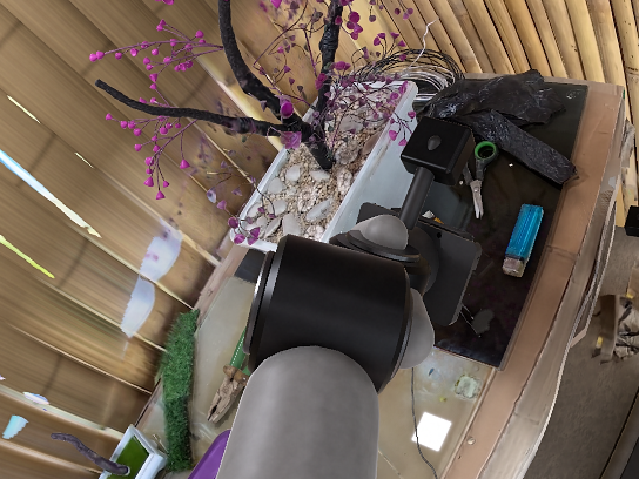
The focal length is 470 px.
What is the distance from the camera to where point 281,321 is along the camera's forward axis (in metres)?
0.169

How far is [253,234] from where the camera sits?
0.361 metres

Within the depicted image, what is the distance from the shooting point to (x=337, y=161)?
1.699 ft

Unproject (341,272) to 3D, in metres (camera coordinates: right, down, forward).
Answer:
(0.008, 0.013, 0.179)

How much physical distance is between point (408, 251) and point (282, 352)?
0.101 metres

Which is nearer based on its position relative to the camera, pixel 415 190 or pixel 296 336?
pixel 296 336

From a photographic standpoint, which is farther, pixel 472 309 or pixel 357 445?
pixel 472 309

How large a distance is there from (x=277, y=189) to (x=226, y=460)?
1.365ft

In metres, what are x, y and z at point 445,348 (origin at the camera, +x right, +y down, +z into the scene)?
(0.129, 0.109, 0.457)

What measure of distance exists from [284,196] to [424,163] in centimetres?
24.4

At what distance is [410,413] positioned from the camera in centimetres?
43.8

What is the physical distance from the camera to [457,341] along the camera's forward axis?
0.454m

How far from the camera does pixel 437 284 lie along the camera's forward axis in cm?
33.4

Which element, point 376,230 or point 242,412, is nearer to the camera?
point 242,412

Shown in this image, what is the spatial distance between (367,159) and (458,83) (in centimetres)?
25.2

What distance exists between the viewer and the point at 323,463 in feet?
0.432

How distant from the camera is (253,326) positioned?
179 millimetres
